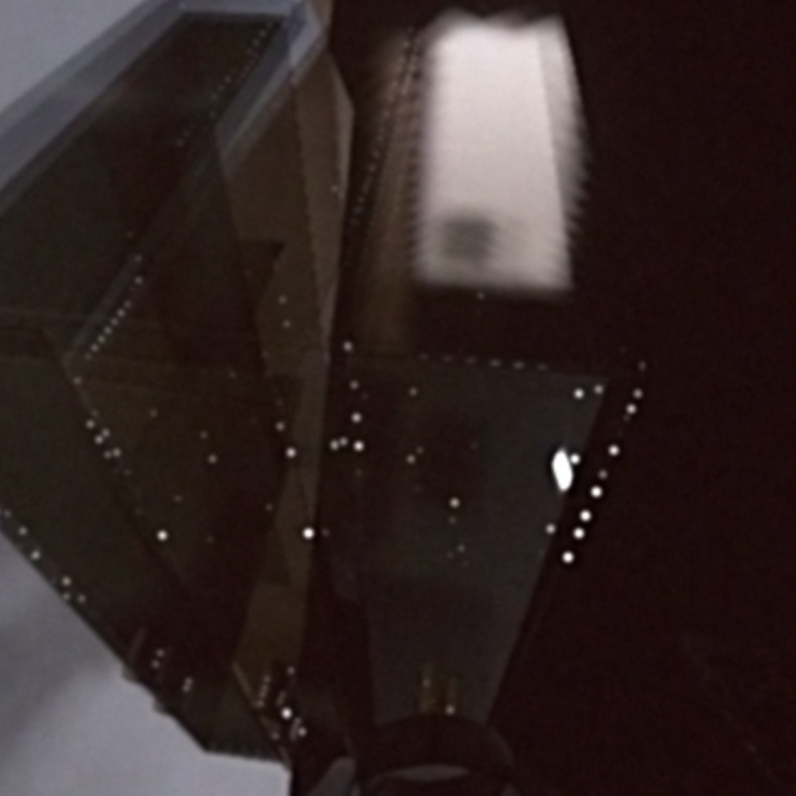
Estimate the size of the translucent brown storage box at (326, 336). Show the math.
Actual span ≈ 14.0 cm
Edge pixels: (50, 586), (590, 100)
Apparent span = √((590 - 50)² + (586 - 100)²) = 726 px
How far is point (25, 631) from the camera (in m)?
0.130
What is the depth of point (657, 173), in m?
1.189
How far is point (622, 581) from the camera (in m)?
1.142
